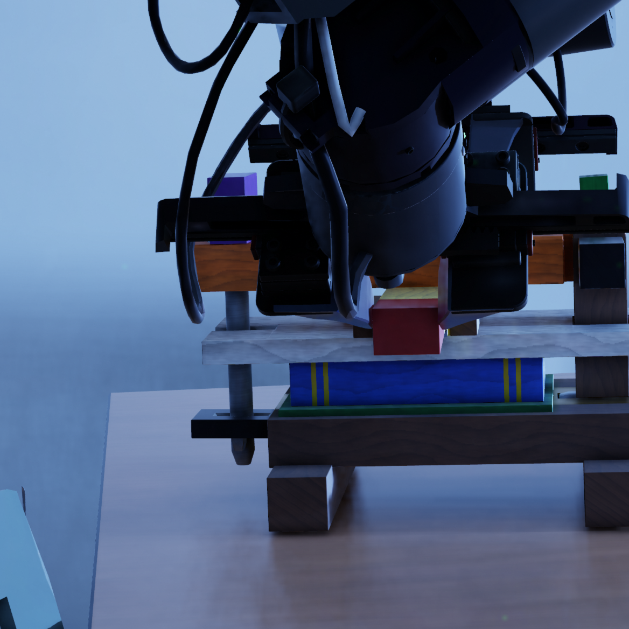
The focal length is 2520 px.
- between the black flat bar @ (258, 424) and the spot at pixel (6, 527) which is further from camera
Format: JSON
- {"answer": "black flat bar @ (258, 424)"}
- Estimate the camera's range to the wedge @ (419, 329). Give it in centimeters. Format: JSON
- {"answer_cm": 97.9}
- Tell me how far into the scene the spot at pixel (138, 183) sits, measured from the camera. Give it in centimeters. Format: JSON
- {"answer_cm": 271.9}
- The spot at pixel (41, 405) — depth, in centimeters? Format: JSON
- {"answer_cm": 274.4}
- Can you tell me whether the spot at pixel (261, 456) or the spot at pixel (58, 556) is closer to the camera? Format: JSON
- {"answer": "spot at pixel (261, 456)"}
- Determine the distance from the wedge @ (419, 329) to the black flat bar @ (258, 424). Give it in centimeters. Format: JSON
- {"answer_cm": 11.2}
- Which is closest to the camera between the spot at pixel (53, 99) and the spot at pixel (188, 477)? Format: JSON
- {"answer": "spot at pixel (188, 477)"}
